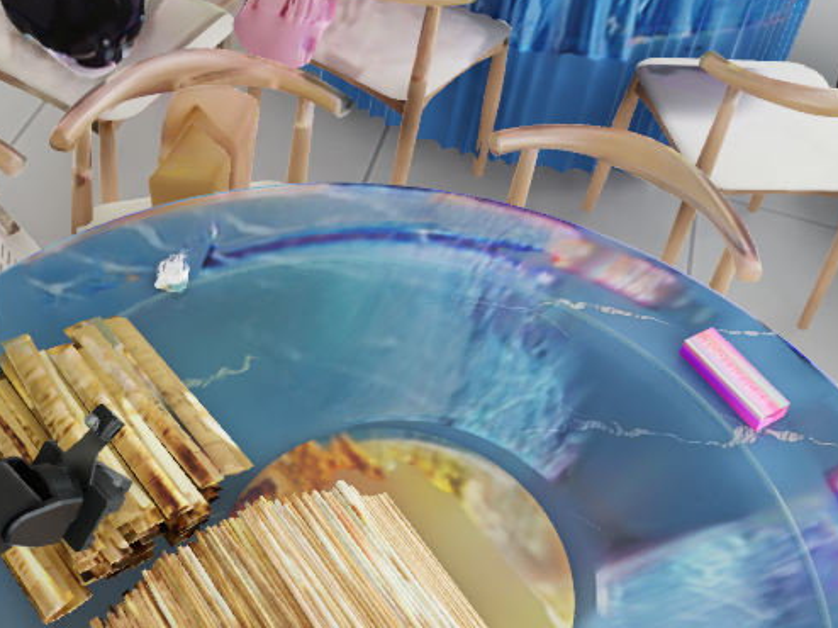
Which lies at a shorter distance from the camera: the small pink box or the chopstick sleeve at (38,379)?
Answer:
The chopstick sleeve
